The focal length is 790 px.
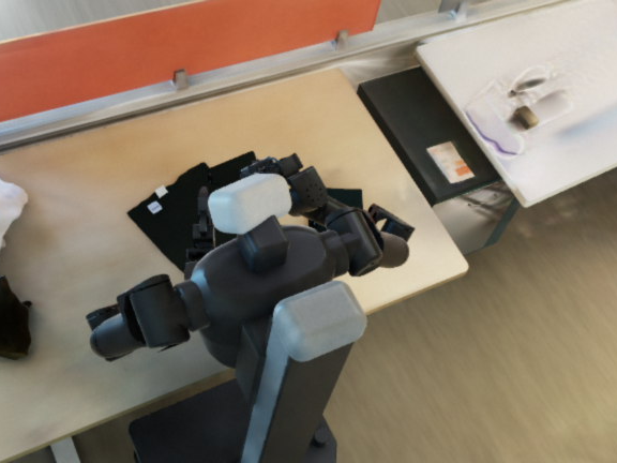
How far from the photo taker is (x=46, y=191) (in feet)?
7.752

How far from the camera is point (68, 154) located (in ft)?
8.022

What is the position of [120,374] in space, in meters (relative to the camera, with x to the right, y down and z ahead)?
(-0.493, 0.376, 2.088)

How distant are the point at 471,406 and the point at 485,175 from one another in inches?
34.78

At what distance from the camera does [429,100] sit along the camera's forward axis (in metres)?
2.976

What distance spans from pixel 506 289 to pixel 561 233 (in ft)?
1.442

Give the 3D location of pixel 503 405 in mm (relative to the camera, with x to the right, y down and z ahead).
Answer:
(750, 668, 2991)

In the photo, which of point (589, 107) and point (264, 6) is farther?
point (589, 107)

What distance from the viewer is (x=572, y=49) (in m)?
3.044

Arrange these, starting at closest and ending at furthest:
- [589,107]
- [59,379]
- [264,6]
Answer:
[59,379] → [264,6] → [589,107]

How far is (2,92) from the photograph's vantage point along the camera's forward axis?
228.8 cm

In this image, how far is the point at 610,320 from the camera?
3270 mm

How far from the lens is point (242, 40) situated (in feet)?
8.419

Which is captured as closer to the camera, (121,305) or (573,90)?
(121,305)

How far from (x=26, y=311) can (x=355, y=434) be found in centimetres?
129.3

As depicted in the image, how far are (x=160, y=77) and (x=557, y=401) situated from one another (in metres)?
1.915

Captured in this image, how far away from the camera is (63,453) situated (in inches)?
104.09

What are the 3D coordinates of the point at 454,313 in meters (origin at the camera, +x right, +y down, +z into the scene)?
(0.595, 0.334, 3.183)

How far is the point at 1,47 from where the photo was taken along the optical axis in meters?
2.159

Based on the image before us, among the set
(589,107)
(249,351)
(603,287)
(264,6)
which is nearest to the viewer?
(249,351)

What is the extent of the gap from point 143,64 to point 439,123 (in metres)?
1.109

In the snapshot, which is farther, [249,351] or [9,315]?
[9,315]

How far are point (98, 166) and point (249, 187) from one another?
1.032m
